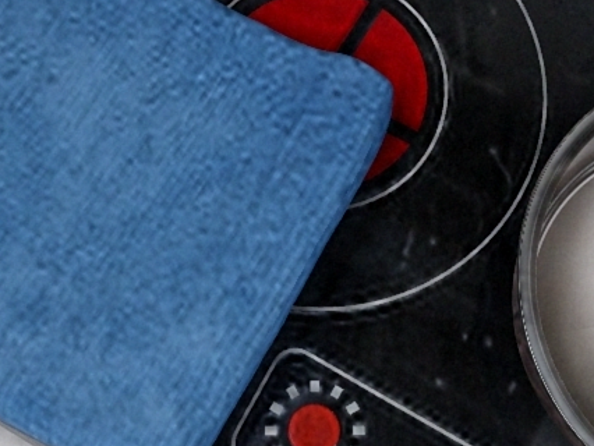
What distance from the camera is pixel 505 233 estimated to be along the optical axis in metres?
0.262

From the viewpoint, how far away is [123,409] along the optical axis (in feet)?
0.799

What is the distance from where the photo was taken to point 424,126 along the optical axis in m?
0.269

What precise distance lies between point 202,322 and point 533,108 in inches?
3.67

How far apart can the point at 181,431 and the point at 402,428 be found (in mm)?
48

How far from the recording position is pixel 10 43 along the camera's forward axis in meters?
0.267

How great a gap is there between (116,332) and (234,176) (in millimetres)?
44

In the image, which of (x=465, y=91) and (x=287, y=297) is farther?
(x=465, y=91)

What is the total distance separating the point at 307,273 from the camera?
25.3 cm

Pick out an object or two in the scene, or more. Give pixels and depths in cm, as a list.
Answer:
- blue folded cloth (38, 148): 26.0 cm

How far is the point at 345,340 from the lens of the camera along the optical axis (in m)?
0.255

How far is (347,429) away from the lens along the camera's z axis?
250 millimetres

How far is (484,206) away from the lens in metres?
0.264

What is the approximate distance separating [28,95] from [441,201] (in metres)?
0.098

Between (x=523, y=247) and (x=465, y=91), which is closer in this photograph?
(x=523, y=247)

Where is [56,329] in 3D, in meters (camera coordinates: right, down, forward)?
(-0.052, 0.023, 0.248)

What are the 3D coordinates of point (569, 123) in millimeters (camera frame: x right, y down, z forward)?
(64, -23, 270)
